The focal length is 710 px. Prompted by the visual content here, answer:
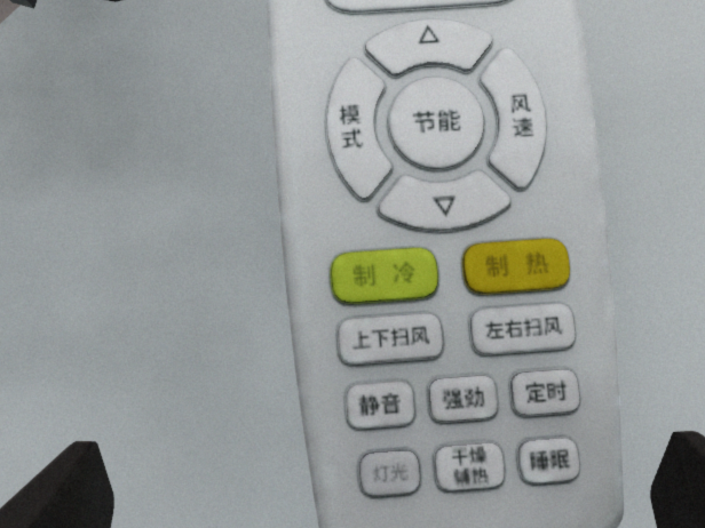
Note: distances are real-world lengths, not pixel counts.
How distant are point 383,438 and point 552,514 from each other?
0.087 feet

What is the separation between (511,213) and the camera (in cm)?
10.9

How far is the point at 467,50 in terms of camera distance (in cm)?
11.2

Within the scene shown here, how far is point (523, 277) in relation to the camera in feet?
0.349

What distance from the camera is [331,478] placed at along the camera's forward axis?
10.3 centimetres

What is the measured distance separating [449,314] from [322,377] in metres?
0.021

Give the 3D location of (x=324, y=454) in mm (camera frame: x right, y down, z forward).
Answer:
(-4, 28, 103)

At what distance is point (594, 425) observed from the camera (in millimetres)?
104

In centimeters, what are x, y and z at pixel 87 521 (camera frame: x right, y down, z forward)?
(-3.5, 3.4, 9.4)

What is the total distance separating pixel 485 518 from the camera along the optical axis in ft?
0.335

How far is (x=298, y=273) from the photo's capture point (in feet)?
0.351

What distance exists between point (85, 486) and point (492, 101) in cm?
8.1

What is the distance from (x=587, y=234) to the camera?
0.356ft

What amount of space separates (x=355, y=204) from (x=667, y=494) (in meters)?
0.060

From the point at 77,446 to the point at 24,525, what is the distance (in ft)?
0.056

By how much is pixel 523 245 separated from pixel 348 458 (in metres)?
0.041

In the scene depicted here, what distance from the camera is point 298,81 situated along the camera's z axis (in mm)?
112

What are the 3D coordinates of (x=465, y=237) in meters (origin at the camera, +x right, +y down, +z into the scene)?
(0.017, -0.004, 0.108)
